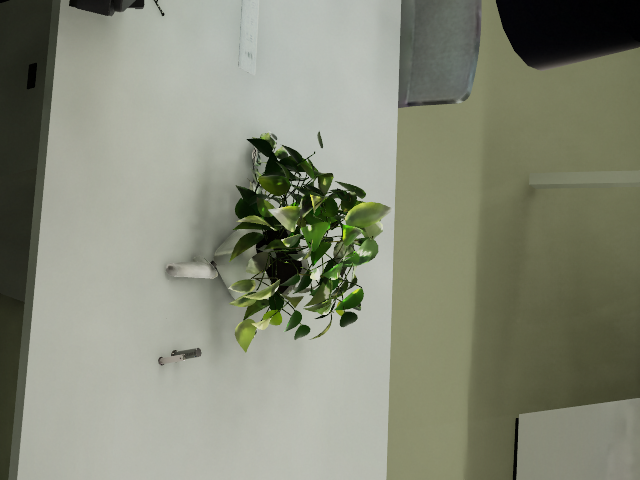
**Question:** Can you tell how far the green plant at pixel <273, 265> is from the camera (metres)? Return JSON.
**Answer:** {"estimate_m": 4.55}

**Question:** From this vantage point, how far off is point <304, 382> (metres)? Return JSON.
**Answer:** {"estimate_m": 4.78}

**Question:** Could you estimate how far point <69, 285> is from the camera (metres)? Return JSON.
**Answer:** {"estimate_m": 4.19}

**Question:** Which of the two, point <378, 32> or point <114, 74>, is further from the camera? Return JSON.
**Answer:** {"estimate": "point <378, 32>"}

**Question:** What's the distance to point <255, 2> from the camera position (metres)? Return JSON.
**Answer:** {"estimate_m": 4.86}

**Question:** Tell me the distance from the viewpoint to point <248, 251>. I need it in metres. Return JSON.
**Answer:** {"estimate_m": 4.51}

